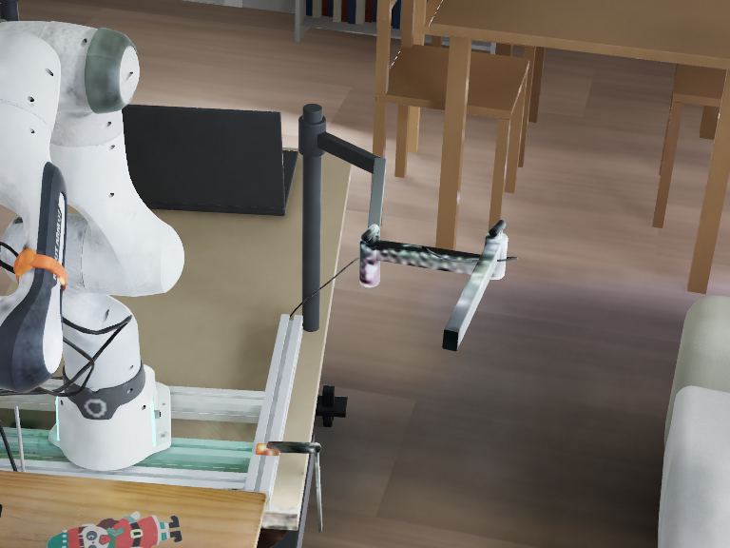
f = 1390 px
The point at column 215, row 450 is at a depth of 2.12 meters.
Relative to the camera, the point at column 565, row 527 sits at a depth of 3.14 meters.
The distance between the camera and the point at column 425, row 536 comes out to 3.10 meters.
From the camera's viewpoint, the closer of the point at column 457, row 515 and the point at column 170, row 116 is the point at column 170, row 116.
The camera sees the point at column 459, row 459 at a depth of 3.34 meters.
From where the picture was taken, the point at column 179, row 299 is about 2.54 meters away.
